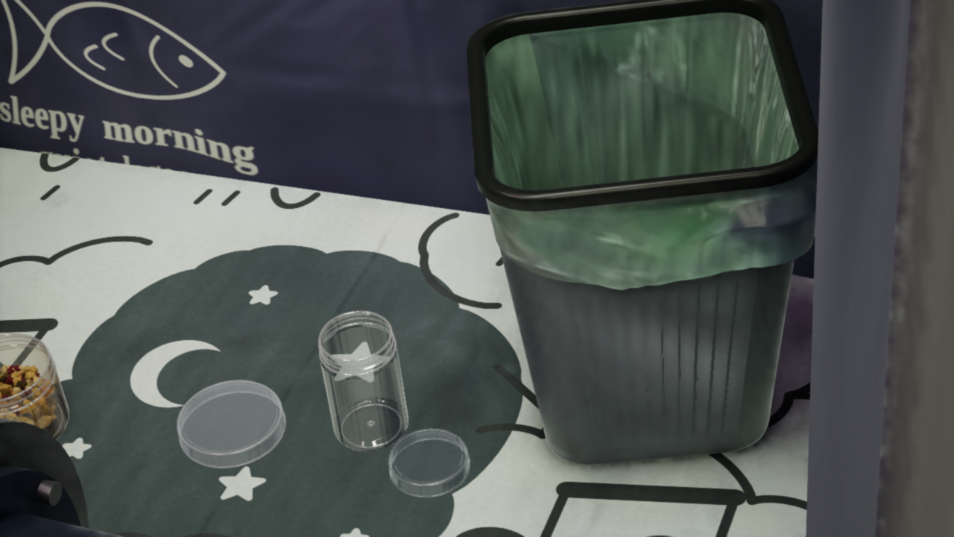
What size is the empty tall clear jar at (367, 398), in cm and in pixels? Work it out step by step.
Real size ~ 11.0 cm
Endpoints: (350, 311), (377, 450)
Size in pixels = sqrt((377 - 350)**2 + (450 - 311)**2) = 142 px
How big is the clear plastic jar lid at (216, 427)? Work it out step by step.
Real size ~ 8.3 cm
Endpoints: (179, 437), (283, 411)
Size in pixels = sqrt((283 - 179)**2 + (437 - 411)**2) = 107 px
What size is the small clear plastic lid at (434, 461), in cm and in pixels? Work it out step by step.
Real size ~ 6.1 cm
Endpoints: (389, 467), (469, 458)
Size in pixels = sqrt((469 - 389)**2 + (467 - 458)**2) = 81 px
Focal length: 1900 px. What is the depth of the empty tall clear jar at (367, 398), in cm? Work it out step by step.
Depth = focal length * real size / size in pixels = 1900 * 11.0 / 142 = 147.2 cm
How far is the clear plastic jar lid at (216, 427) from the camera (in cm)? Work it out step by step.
Depth = focal length * real size / size in pixels = 1900 * 8.3 / 107 = 147.4 cm
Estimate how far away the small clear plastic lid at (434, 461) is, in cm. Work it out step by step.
Depth = focal length * real size / size in pixels = 1900 * 6.1 / 81 = 143.1 cm
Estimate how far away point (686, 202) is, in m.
1.246
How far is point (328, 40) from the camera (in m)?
1.617
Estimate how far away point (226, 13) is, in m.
1.615
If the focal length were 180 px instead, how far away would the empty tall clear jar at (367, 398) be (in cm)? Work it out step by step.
Depth = focal length * real size / size in pixels = 180 * 11.0 / 142 = 13.9 cm
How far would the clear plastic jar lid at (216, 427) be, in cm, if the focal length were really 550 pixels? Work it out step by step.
Depth = focal length * real size / size in pixels = 550 * 8.3 / 107 = 42.7 cm
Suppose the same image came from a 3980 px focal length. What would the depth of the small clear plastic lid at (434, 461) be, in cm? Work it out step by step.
Depth = focal length * real size / size in pixels = 3980 * 6.1 / 81 = 299.7 cm
